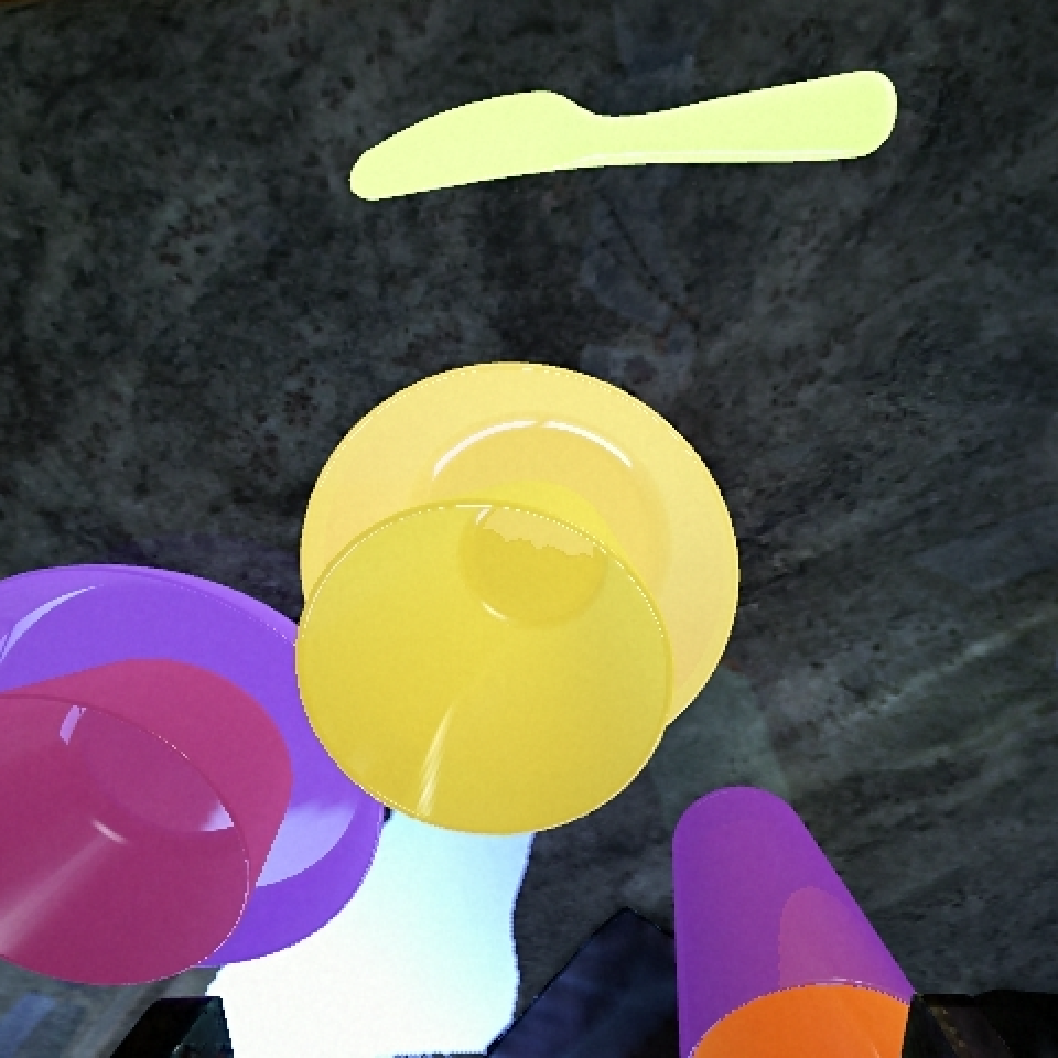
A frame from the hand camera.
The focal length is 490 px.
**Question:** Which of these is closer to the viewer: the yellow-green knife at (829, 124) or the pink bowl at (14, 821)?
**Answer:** the yellow-green knife

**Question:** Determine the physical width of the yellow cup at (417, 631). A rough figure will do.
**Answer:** about 3 inches

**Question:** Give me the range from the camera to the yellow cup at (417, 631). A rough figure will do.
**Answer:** about 6 inches

